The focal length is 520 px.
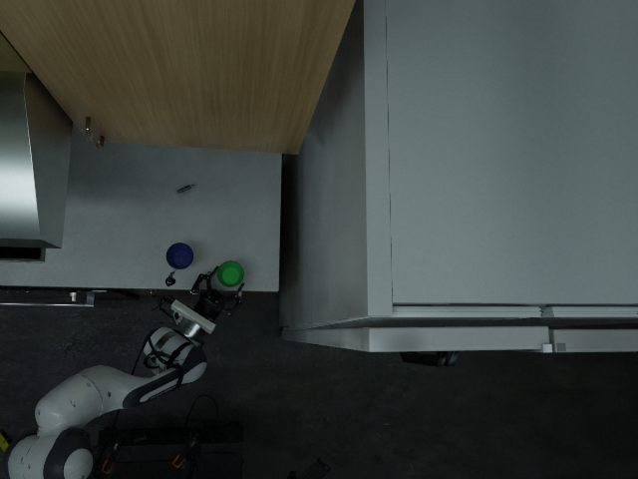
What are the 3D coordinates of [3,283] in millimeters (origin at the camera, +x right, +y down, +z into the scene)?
(-910, 128, 1502)

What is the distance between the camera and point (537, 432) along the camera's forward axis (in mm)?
2586

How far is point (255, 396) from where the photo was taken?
2.401 meters

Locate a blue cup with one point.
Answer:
(172,260)

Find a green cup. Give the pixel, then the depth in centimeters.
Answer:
(228, 272), 159.8 centimeters

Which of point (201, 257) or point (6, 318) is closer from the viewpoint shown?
point (201, 257)

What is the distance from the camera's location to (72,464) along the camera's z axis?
104.1 centimetres

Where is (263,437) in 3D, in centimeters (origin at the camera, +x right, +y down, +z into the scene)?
(-25.3, 90.3, 237.8)

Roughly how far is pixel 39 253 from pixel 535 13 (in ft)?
4.647

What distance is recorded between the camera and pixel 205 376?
2380mm

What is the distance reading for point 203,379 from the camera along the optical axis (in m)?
2.377

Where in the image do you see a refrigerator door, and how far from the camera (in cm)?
(375, 334), 80.5 cm

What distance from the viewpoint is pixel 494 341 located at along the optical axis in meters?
0.834

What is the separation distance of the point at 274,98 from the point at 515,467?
237.1 centimetres

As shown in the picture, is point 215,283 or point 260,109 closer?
point 260,109

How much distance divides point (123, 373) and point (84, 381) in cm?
9.4

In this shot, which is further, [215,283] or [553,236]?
[215,283]

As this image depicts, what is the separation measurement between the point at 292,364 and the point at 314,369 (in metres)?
0.107

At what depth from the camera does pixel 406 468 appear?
2457 mm

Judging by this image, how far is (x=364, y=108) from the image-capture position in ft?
2.827
